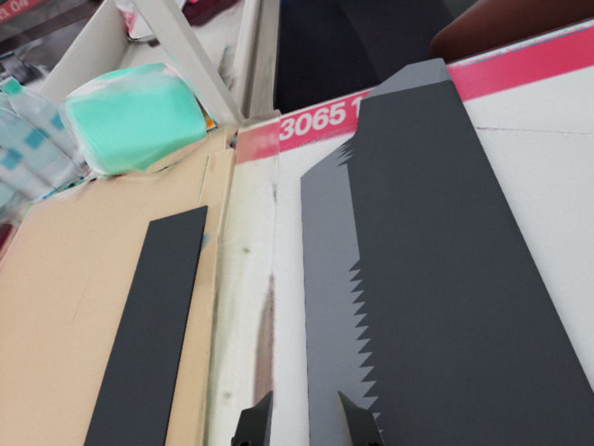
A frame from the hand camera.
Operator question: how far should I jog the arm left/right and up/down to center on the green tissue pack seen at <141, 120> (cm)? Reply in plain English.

Lining the jaws up with the green tissue pack seen at <141, 120> requires a translation of 19.8 centimetres to the left and 21.5 centimetres up.

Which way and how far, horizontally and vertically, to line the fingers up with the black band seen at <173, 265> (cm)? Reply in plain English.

Along its own axes, the gripper should go toward the black band by 13.2 centimetres to the left and 4.5 centimetres up.

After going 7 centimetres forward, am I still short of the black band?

yes

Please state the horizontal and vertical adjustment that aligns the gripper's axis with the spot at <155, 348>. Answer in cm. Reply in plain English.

The sideways and vertical offset from the gripper's axis to the spot at <155, 348> is 13.1 centimetres to the left and 2.2 centimetres down.

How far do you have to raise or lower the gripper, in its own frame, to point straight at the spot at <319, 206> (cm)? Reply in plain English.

In the tool frame, the up-or-down offset from the tool line to the spot at <319, 206> is 10.6 centimetres up.

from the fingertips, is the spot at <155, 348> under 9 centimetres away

no

